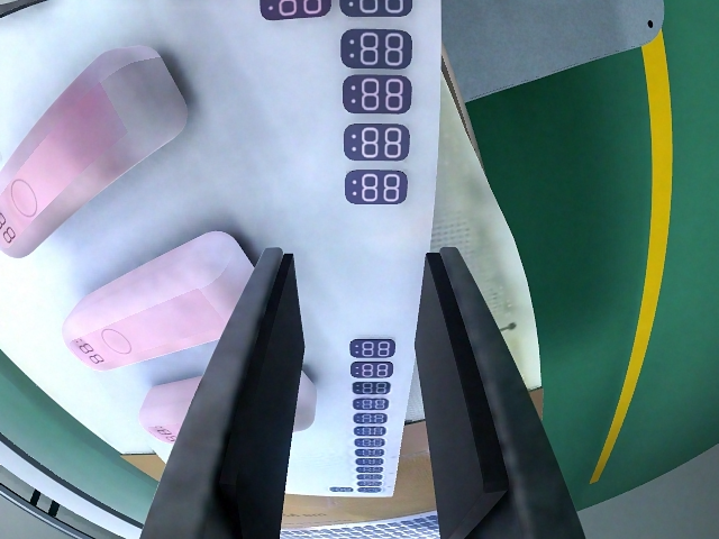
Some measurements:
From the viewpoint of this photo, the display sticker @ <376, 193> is 10.4 cm away.
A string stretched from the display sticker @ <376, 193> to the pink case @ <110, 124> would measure 7.4 cm.
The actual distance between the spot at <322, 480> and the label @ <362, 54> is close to 24.9 cm.
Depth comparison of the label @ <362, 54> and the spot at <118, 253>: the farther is the spot at <118, 253>.
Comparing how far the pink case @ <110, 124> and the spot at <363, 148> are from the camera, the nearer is the pink case @ <110, 124>.
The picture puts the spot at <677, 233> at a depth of 93.8 cm.
